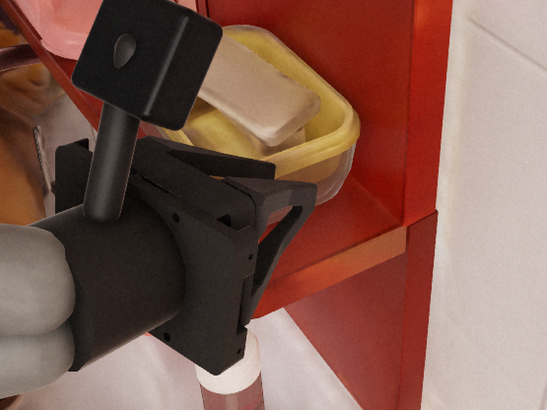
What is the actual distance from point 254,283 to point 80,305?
0.306ft

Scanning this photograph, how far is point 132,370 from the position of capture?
802 mm

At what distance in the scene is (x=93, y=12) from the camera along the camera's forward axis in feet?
2.140

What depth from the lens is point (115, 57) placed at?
12.11 inches

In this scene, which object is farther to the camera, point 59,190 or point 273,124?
point 273,124

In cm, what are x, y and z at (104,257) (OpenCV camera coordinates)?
(-6.0, 1.9, 31.7)

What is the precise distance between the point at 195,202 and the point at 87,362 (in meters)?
0.071

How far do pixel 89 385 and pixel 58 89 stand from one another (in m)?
0.384

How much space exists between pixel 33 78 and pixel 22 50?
32.9 cm

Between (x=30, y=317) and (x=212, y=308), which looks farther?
(x=212, y=308)

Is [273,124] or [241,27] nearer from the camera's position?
[273,124]

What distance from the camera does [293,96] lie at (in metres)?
0.484

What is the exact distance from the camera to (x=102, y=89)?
0.310m

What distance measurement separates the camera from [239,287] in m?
0.330

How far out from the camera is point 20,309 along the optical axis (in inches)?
11.74

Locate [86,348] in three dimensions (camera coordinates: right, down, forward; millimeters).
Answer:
(-67, 51, 318)

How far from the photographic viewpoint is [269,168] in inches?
16.91
